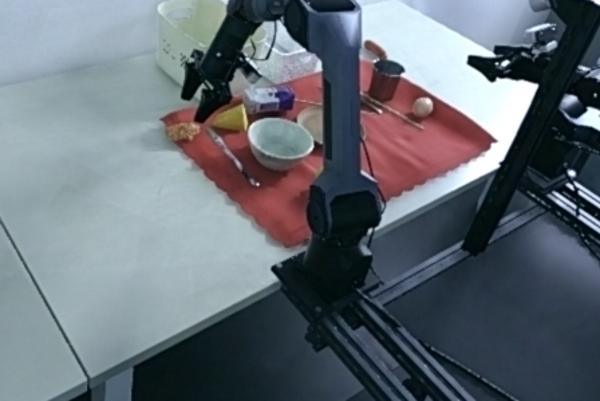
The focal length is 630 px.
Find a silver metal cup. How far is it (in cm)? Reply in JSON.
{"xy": [381, 81], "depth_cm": 144.1}
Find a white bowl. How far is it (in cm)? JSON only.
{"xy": [280, 138], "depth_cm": 127.4}
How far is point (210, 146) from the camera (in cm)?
123.9
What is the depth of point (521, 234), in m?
1.174
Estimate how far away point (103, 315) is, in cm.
89.3
